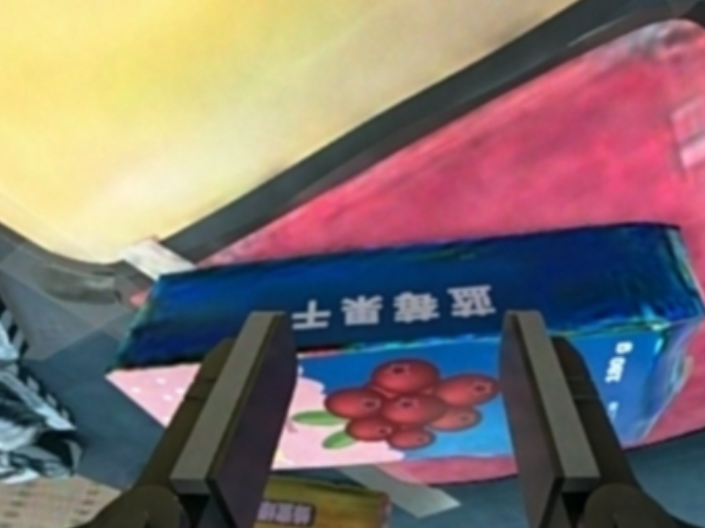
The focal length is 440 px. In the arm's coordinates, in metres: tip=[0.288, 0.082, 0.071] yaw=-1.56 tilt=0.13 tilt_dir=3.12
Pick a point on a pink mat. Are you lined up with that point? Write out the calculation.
Pink mat: at (494, 50)
Where the gripper would land: (406, 154)
Error right in the image ≈ 0.028 m
Error up in the image ≈ 0.038 m
Image right, in the arm's axes = (cos(yaw), sin(yaw)) = (cos(-1.56), sin(-1.56)) = (0.011, -1.000)
Image up, in the arm's axes = (-sin(yaw), cos(yaw)) = (1.000, 0.011)
Move = error right × image right + error up × image up = 0.028 × (0.011, -1.000) + 0.038 × (1.000, 0.011) = (0.038, -0.028) m
New position = tip + move = (0.288, 0.082) + (0.038, -0.028) = (0.326, 0.054) m
Length of the move = √(0.038² + (-0.028)²) = 0.047 m
Lined up (within 0.02 m)? 0.047 ≥ 0.02, so no
